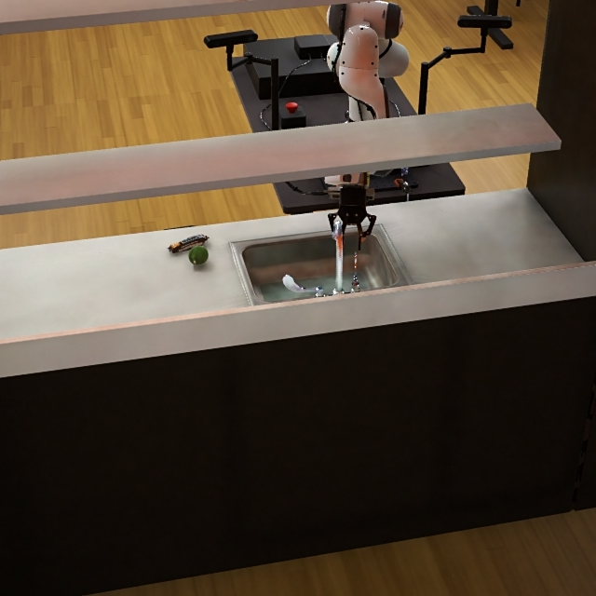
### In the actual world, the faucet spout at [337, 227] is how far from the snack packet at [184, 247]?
0.57 m

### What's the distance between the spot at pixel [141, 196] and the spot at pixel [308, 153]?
0.43 m

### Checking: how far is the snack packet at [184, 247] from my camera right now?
3.40 m

